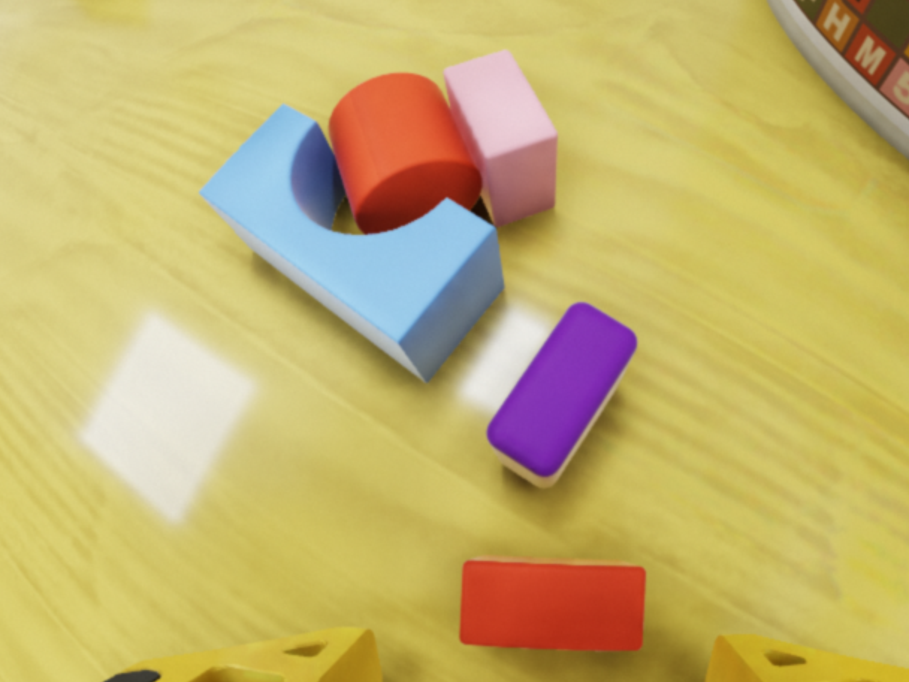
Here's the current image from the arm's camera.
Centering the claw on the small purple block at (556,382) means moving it 0.2 cm to the right and 3.8 cm up.
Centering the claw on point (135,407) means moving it 10.3 cm to the left and 2.1 cm up.
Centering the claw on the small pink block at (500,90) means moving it 1.0 cm to the left and 8.9 cm up.
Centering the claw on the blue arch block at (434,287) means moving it 2.0 cm to the left and 5.1 cm up.
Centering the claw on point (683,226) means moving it 3.3 cm to the right and 6.0 cm up.
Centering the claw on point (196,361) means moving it 8.5 cm to the left and 3.1 cm up.
